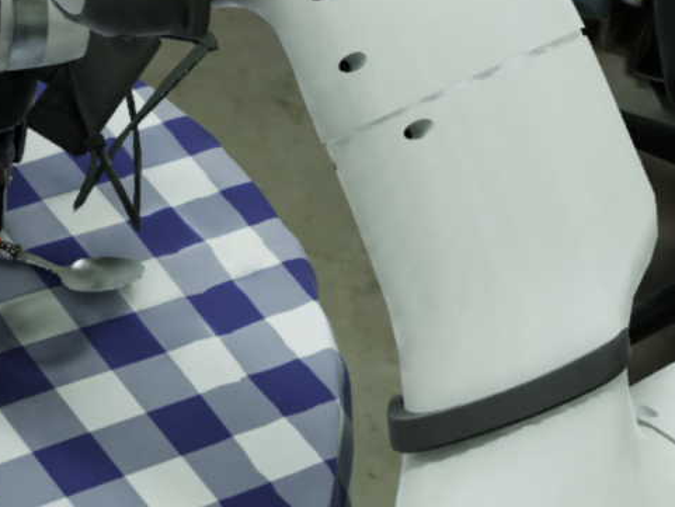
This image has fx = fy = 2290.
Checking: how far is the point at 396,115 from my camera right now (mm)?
847 mm.
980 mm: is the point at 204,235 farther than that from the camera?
Yes.
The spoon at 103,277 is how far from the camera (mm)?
1551 mm.
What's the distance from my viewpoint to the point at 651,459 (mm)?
849 mm.
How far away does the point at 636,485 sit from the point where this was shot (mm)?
836 mm.
